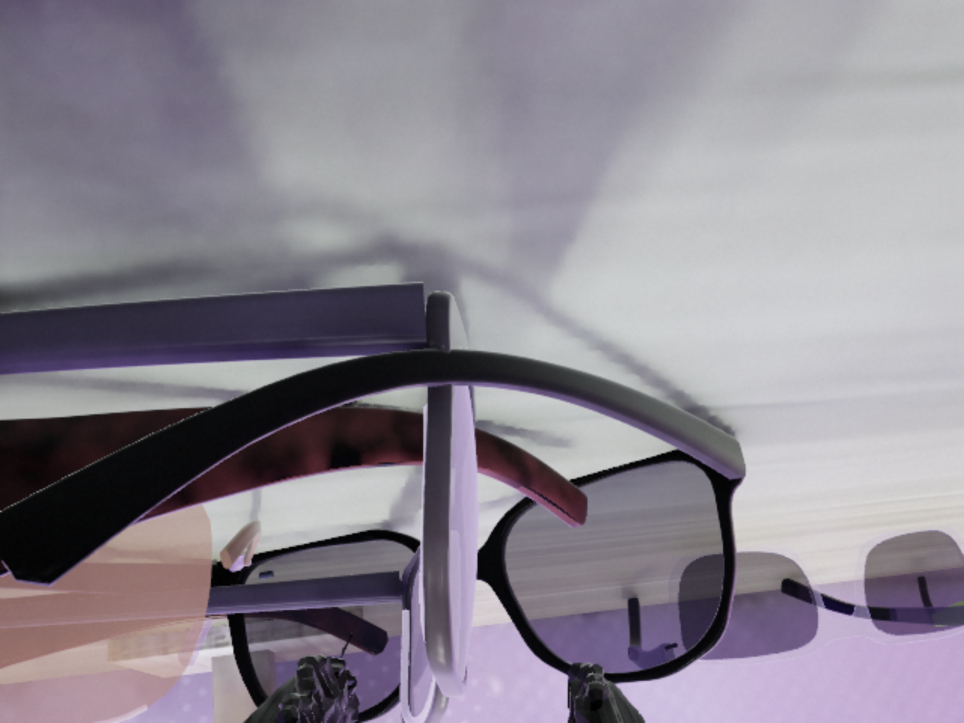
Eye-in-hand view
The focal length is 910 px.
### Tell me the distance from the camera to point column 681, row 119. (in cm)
around 8.2 cm

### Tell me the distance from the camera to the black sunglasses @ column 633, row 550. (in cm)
around 19.8 cm

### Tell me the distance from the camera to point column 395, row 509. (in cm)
around 20.9 cm

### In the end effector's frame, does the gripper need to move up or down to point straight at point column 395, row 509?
down

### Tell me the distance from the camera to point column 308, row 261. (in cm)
around 9.7 cm

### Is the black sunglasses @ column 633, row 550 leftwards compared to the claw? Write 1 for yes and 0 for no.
0

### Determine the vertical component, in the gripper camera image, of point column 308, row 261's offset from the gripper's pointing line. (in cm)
4.2 cm up

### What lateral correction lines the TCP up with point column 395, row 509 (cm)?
2.2 cm left

